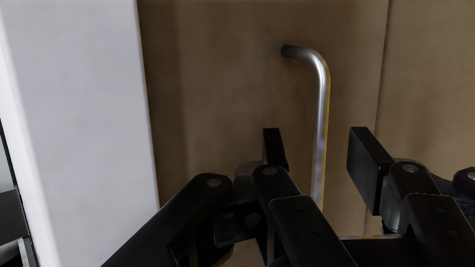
Could you tell me how far to the left or right point (457, 27) is from the fingers?
Answer: 12.4 cm to the right
What is the remaining forward travel for the fingers to reach point (474, 97)?
Answer: about 14.7 cm
i need the depth for point (297, 161)
Answer: about 21.8 cm
Gripper pointing at point (297, 161) with under 4.3 cm of offset from its axis? Answer yes or no.
Answer: yes
